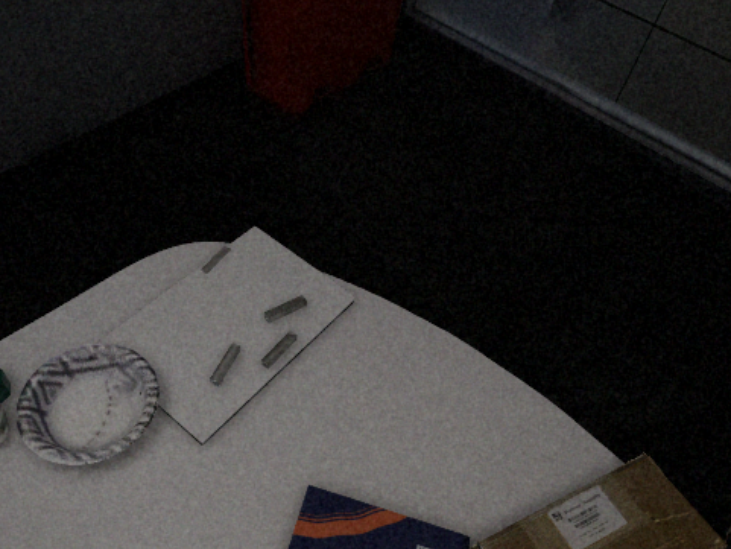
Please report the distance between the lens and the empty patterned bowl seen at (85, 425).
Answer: Somewhere near 0.769 m.
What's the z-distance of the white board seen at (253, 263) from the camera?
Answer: Somewhere near 0.949 m.
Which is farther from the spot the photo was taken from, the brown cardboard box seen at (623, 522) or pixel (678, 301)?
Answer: That's pixel (678, 301).
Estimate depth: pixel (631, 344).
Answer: It's 1.921 m away.
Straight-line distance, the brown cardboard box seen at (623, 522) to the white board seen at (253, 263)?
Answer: That's roughly 0.577 m.
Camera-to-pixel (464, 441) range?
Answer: 0.823 m.
